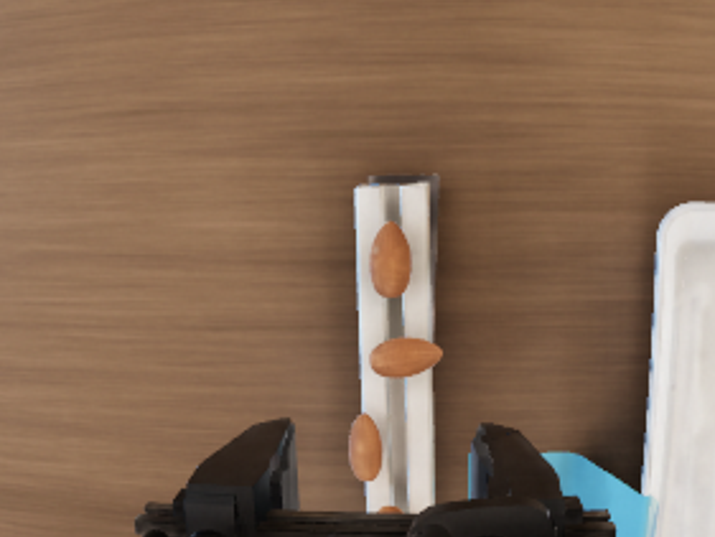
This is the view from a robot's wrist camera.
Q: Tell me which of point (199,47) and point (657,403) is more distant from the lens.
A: point (199,47)
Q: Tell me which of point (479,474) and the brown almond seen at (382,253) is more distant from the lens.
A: brown almond seen at (382,253)
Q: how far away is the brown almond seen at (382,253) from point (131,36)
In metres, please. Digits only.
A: 0.107
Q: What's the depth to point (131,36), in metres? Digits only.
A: 0.239
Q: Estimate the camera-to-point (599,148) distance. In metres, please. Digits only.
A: 0.229
